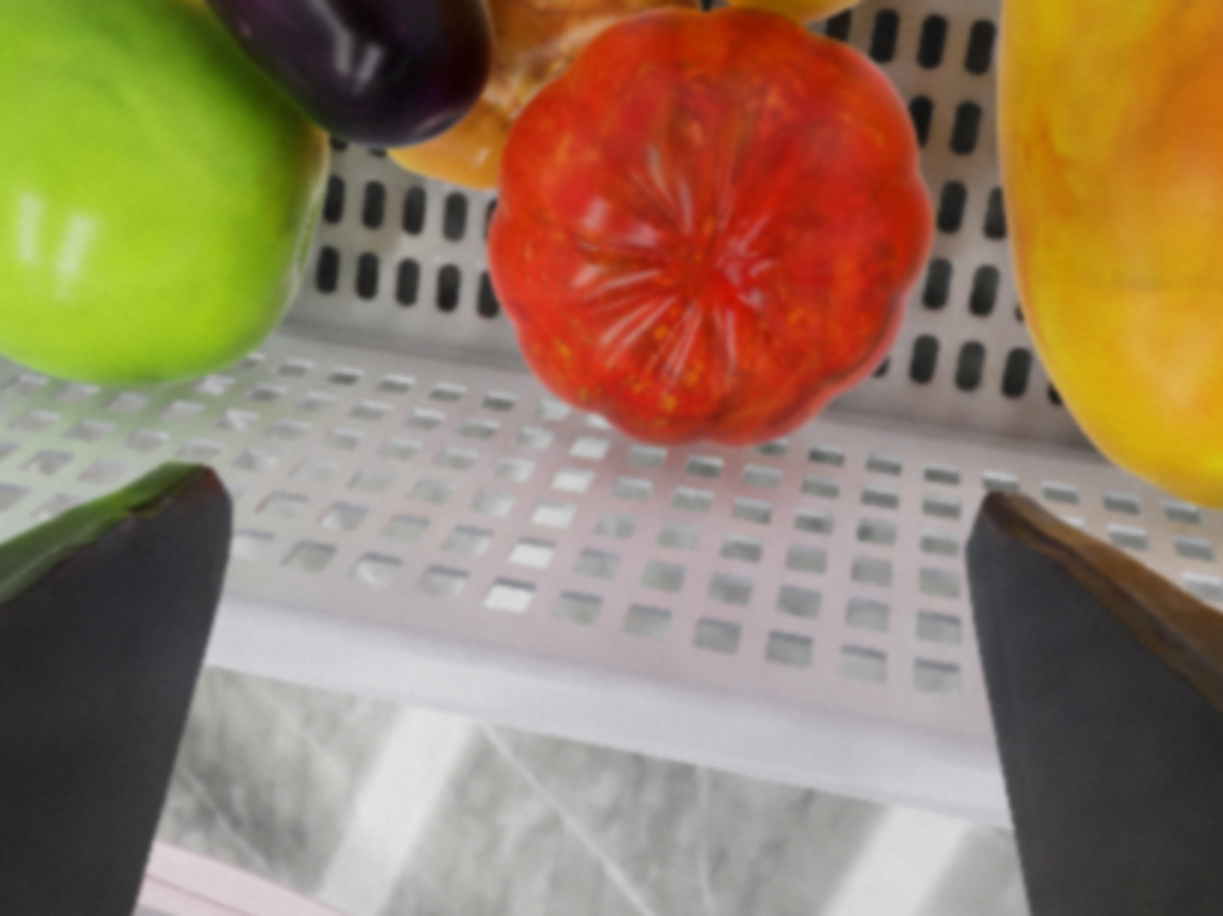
[request] Determine whether the red orange vegetable is narrower than 1.7 inches.
[reply] No.
[request] Depth estimate for the green apple, please. (in inches) Roughly is fine. Write numbers in words.
[reply] Nine inches.
[request] If I drew a straight line from the orange yellow mango seen at (1209, 49) to the green apple seen at (66, 102), how long would it be, in inches? Roughly is fine. Write numbers in words.
[reply] Seven inches.
